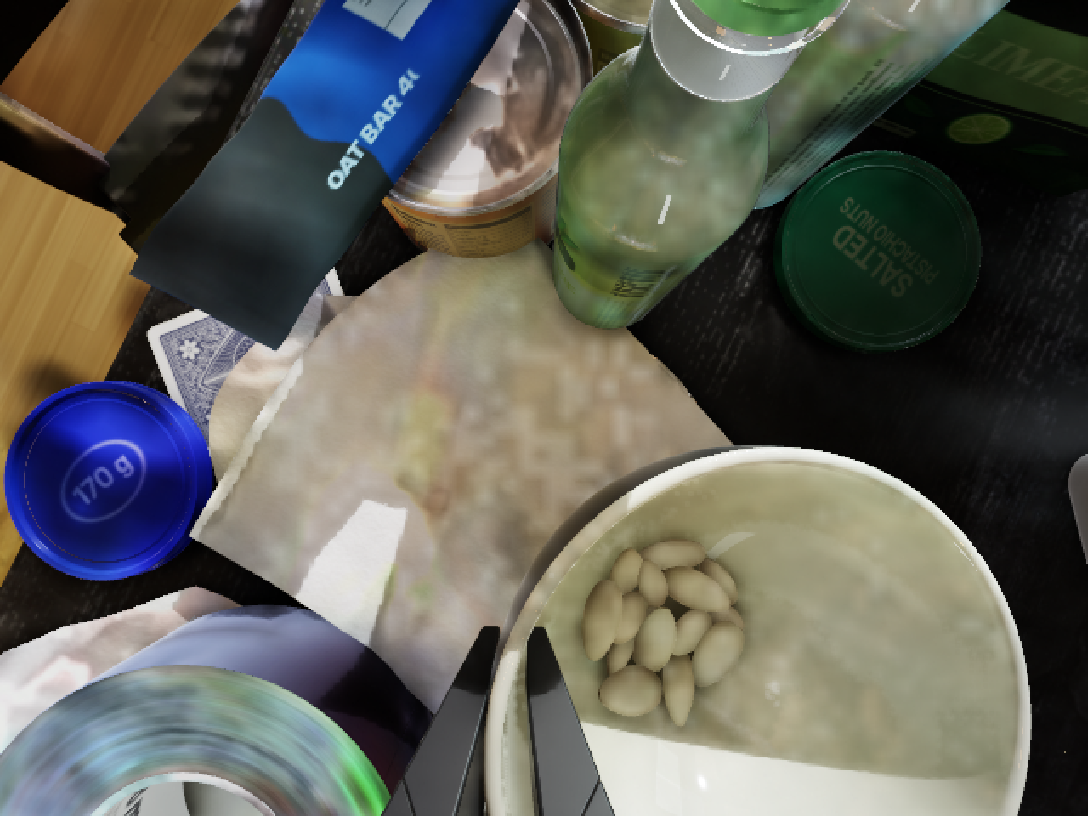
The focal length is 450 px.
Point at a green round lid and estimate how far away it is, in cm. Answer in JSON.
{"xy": [862, 279], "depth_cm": 19.3}
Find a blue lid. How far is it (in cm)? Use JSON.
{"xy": [148, 480], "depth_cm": 18.9}
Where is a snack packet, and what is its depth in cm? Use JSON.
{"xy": [223, 228], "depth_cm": 12.8}
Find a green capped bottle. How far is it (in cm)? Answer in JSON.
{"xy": [694, 162], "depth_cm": 8.2}
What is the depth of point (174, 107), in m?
0.487
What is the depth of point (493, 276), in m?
0.183
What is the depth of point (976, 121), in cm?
17.6
